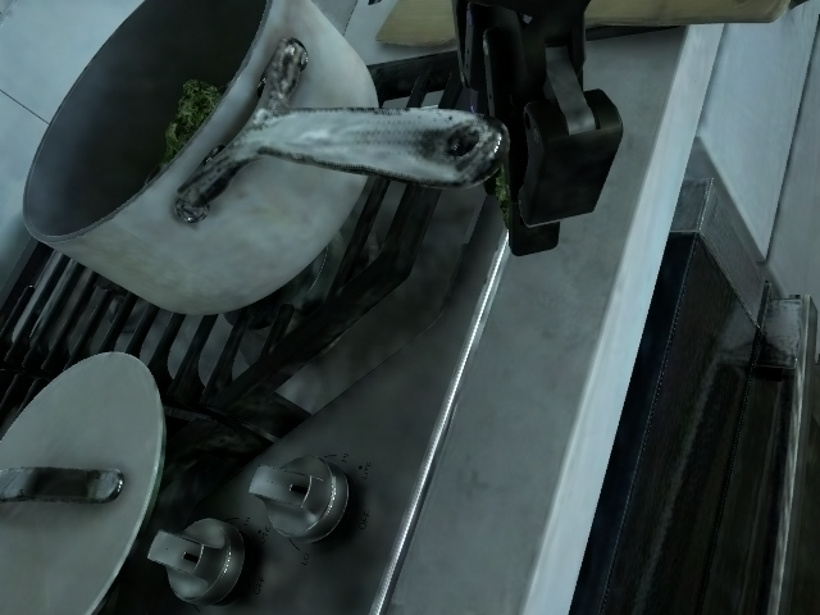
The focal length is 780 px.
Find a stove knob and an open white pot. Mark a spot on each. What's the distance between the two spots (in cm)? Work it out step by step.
Stove knob: at (205, 578), depth ~ 38.5 cm
Open white pot: at (233, 197), depth ~ 37.7 cm
Gap in the image plane ~ 18.8 cm
Depth gap = 38.5 - 37.7 = 0.8 cm
Total distance = sqrt(gap in the image plane**2 + depth gap**2) = sqrt(18.8**2 + 0.8**2) = 18.8 cm
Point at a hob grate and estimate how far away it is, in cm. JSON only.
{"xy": [314, 335], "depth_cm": 42.1}
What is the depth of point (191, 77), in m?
0.53
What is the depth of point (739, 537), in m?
0.54
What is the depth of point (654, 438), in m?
0.43
